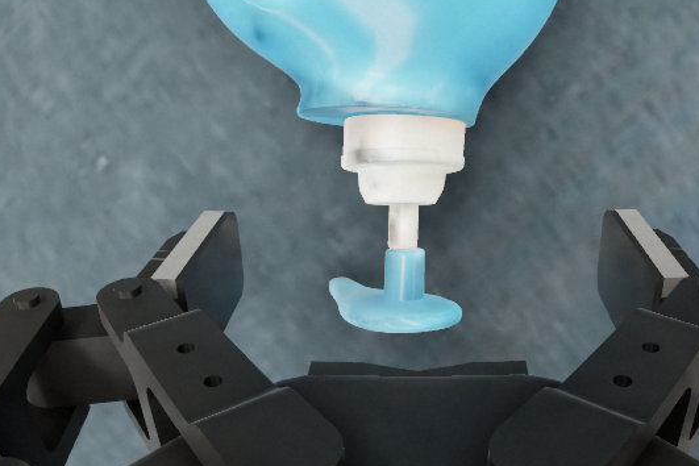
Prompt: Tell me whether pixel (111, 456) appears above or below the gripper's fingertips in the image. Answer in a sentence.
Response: Pixel (111, 456) appears below the gripper's fingertips in the image.

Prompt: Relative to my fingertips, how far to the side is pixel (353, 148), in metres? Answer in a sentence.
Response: Lining my fingers up with pixel (353, 148) takes a sideways move of 0.019 m left.

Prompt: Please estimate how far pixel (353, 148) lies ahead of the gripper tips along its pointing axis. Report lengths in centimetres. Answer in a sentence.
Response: Depth-wise, along the approach, pixel (353, 148) lies in front of the fingers by 3.5 cm.

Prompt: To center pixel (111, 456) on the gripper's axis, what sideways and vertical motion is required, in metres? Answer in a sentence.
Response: It's 0.127 m left and 0.122 m down in the gripper's frame.

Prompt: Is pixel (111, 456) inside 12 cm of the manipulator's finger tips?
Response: Nope

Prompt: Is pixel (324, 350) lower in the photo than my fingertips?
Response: Yep.

